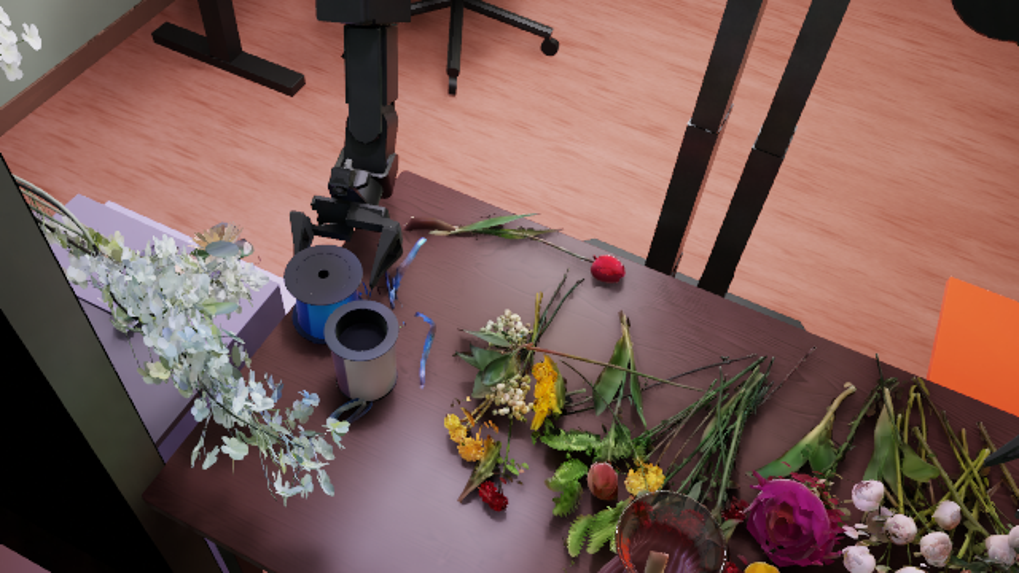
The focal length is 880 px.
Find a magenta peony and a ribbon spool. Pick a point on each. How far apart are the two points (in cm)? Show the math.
Magenta peony: pixel (814, 534), depth ~ 93.5 cm
Ribbon spool: pixel (359, 370), depth ~ 102.4 cm
Difference in the image plane ~ 52.7 cm
Depth difference = 102.4 - 93.5 = 8.9 cm
Distance = sqrt(difference in the image plane**2 + depth difference**2) = sqrt(52.7**2 + 8.9**2) = 53.4 cm
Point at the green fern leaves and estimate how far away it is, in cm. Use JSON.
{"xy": [564, 440], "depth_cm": 103.4}
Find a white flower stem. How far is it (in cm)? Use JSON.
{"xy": [1003, 548], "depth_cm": 94.8}
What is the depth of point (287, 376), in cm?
110.1
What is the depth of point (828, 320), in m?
2.197
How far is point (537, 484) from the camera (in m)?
1.035
